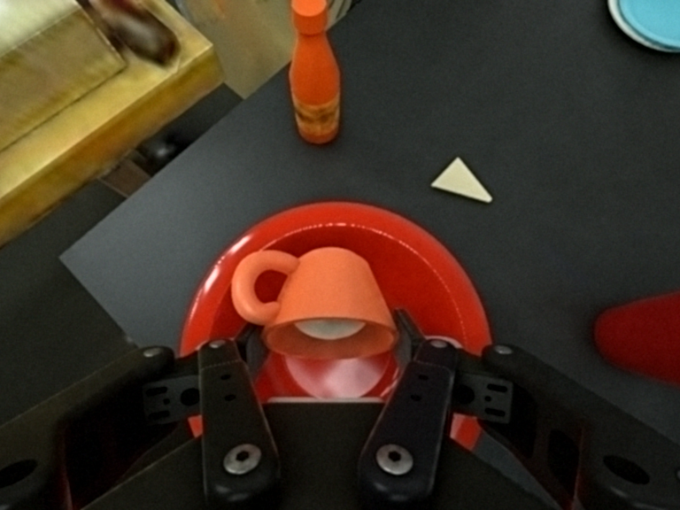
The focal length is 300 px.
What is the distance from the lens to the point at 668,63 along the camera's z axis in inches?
11.18

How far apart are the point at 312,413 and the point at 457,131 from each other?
0.865 feet

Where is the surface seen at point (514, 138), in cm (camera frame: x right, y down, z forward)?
(15.1, -10.1, 26.2)

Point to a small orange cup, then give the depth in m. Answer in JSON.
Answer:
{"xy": [329, 293], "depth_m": 0.120}

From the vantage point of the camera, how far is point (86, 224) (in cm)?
100.7

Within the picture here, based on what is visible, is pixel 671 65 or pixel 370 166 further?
pixel 671 65

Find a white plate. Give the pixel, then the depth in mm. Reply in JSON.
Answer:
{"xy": [613, 8], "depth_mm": 287}

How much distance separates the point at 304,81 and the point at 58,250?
1206mm

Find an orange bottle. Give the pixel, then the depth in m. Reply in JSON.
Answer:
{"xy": [308, 101], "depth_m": 0.207}

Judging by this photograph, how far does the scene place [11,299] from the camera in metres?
0.94

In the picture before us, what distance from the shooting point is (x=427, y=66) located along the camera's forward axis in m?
0.28

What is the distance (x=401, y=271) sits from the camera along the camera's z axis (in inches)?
7.94

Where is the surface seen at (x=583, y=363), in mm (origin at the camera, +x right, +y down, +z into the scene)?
(175, 78, 220)

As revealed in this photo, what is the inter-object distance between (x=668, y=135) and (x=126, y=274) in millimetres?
467

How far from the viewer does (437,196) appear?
248mm

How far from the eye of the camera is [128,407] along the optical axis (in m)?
0.09

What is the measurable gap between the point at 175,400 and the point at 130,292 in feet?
0.56

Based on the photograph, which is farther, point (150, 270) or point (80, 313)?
point (80, 313)

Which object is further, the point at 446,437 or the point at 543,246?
the point at 543,246

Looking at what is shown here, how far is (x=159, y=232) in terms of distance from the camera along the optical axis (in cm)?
23.6
